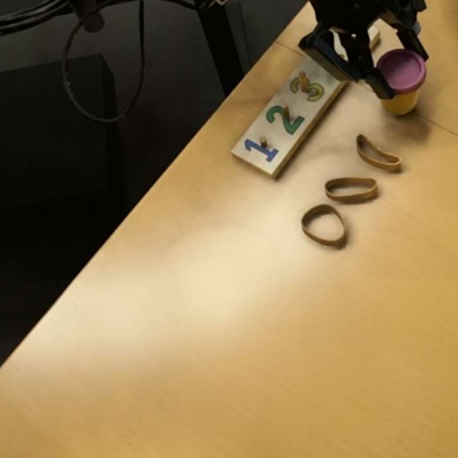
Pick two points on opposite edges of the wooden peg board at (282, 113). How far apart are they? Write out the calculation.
Actual size ≈ 5.4 cm
Opposite edges: (268, 103), (308, 133)
Apparent size = √((308 - 268)² + (133 - 103)²) = 50 px
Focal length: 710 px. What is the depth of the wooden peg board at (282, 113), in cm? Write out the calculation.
Distance from the camera = focal length × actual size / apparent size = 710 × 5.4 / 50 = 76.7 cm
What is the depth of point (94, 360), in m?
0.667
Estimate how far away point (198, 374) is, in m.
0.654
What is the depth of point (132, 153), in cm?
163.9
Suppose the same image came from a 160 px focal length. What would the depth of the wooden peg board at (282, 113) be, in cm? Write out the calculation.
Distance from the camera = focal length × actual size / apparent size = 160 × 5.4 / 50 = 17.3 cm
